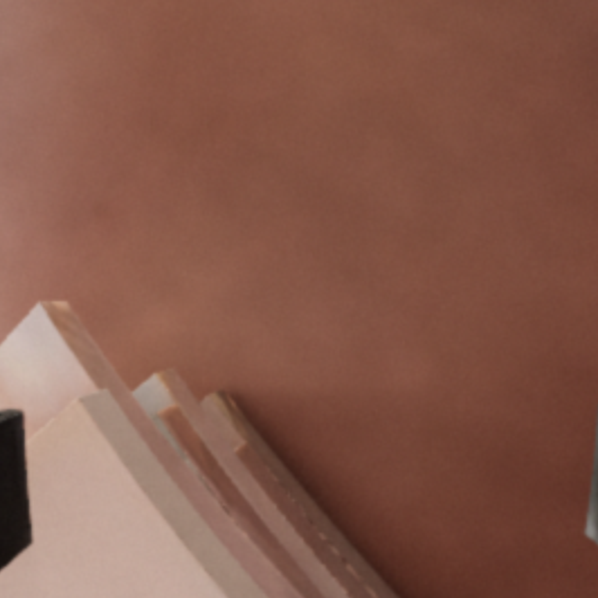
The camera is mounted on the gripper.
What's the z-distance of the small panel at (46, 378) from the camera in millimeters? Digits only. 166
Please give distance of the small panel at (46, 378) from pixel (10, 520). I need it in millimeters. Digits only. 81
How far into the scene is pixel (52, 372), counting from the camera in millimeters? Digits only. 165
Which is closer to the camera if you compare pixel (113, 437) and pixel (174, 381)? pixel (113, 437)
